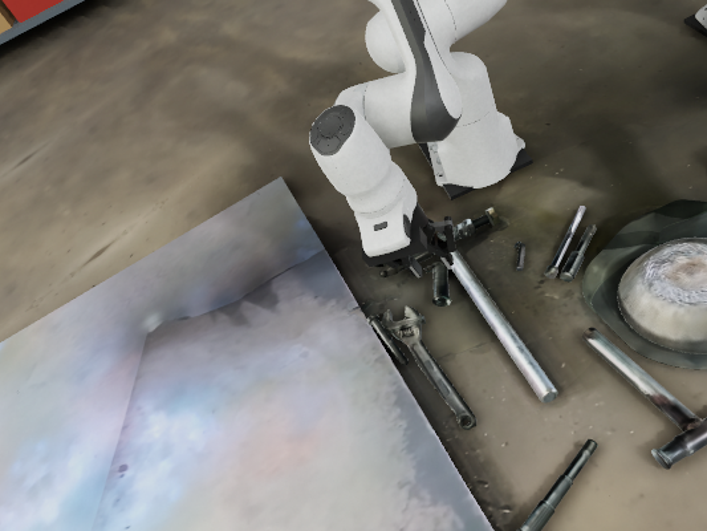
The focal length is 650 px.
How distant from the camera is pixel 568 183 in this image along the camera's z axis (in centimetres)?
119.3

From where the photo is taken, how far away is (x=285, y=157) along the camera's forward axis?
1.584 meters

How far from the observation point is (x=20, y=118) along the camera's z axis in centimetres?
240.1

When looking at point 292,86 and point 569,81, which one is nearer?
point 569,81

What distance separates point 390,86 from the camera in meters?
0.860

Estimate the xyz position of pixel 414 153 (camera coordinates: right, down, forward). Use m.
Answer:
(0.132, -0.244, 1.413)

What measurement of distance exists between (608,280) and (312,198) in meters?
0.664

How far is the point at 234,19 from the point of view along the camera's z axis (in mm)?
2277

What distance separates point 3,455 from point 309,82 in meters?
1.170

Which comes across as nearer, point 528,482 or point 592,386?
point 528,482

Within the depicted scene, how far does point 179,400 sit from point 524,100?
0.934 metres

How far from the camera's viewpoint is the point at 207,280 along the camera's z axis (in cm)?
135.0

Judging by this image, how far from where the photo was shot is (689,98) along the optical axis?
4.020 feet

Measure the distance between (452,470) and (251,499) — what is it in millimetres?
310

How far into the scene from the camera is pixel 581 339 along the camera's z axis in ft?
3.207

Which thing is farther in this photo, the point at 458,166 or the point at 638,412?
the point at 458,166

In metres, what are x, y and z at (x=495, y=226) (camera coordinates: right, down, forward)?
(0.258, -0.071, 1.188)
